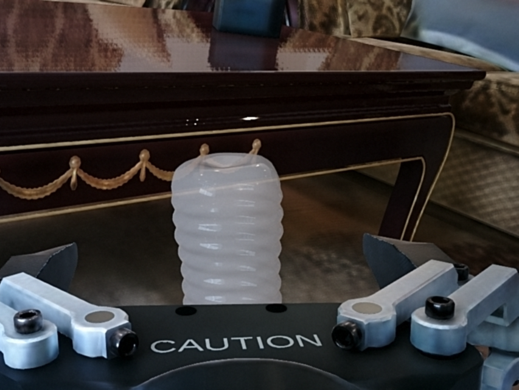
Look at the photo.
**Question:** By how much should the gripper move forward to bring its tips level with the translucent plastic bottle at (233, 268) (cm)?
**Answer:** 6.6 centimetres from the fingertips.

